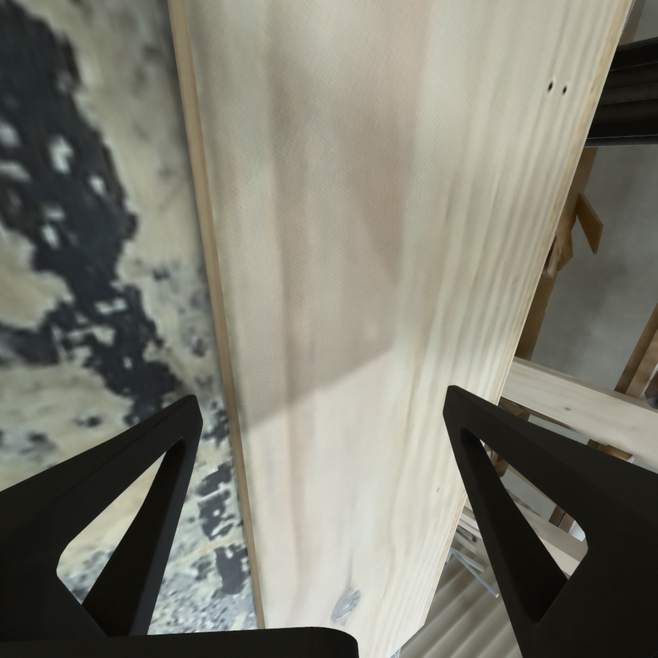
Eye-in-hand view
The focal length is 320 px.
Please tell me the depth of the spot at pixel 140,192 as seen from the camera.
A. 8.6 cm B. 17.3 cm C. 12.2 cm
A
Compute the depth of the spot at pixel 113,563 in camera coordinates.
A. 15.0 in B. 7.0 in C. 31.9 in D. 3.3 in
D
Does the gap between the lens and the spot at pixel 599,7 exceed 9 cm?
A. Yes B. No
A
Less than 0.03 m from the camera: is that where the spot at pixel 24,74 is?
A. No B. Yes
A
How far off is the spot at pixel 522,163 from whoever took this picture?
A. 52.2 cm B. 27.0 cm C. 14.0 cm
C
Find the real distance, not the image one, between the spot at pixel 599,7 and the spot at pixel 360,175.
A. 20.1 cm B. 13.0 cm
B
